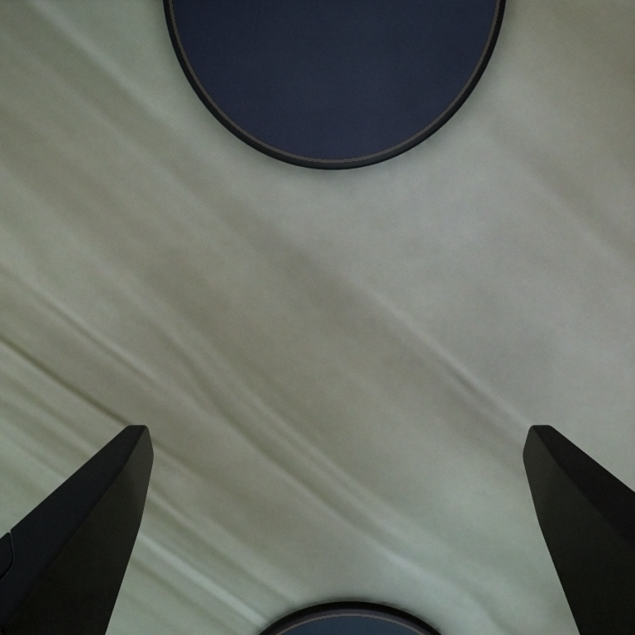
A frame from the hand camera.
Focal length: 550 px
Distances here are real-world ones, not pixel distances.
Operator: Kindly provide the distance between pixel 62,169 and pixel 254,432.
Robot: about 12.3 cm
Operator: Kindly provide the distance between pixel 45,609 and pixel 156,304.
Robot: about 13.9 cm
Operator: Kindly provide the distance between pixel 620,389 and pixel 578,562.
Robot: about 13.7 cm
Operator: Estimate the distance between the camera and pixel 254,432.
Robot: about 22.5 cm
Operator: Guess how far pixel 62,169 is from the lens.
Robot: about 19.9 cm
